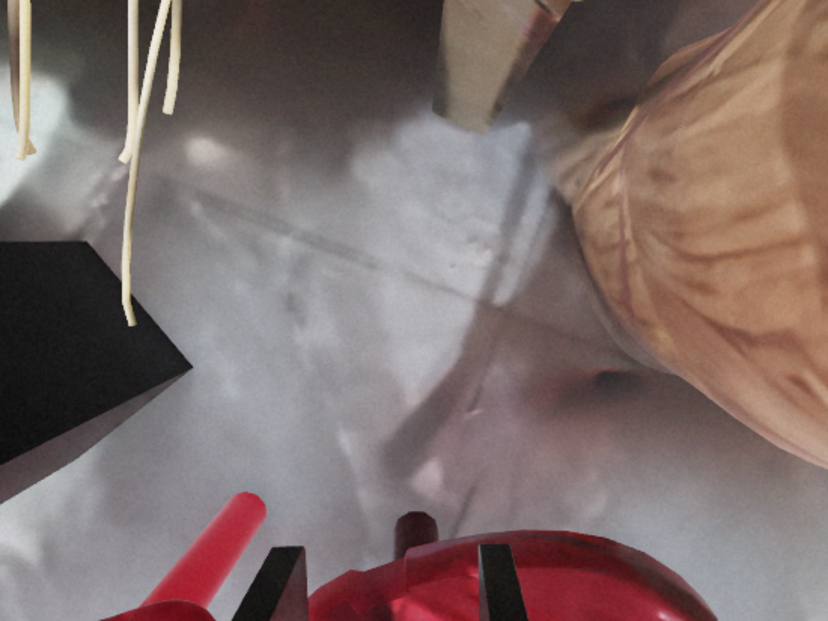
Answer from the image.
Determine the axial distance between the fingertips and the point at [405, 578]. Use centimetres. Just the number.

29

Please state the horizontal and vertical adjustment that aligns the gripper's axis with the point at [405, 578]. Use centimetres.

left by 1; down by 14

